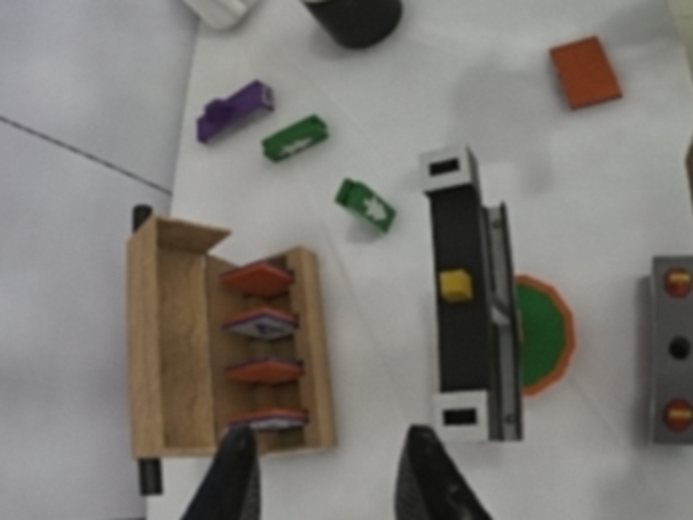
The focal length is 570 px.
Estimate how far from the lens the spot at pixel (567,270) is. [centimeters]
44.4 cm
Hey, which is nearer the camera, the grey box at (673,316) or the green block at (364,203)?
The grey box
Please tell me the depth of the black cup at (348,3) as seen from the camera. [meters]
0.546 m
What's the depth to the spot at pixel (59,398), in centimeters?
51.2 cm
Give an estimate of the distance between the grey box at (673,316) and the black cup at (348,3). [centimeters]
41.6 cm
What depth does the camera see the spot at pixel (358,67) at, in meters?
0.610 m
